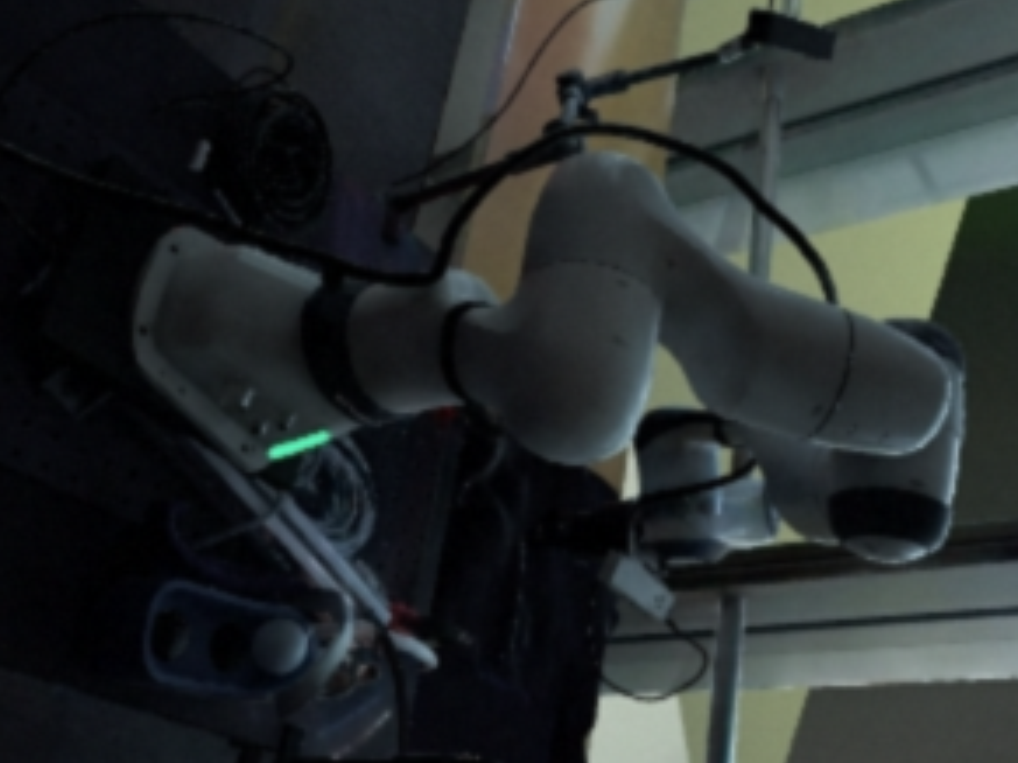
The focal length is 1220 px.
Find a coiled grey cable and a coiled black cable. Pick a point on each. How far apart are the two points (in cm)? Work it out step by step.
Coiled grey cable: pixel (365, 505), depth ≈ 122.3 cm
Coiled black cable: pixel (292, 113), depth ≈ 119.8 cm
Difference across the image ≈ 39.1 cm
Depth difference = 122.3 - 119.8 = 2.5 cm
Straight-line distance = sqrt(difference across the image^2 + depth difference^2) = sqrt(39.1^2 + 2.5^2) = 39.2 cm
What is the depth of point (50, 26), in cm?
102.5
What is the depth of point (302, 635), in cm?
106.3
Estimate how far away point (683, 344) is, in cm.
95.3
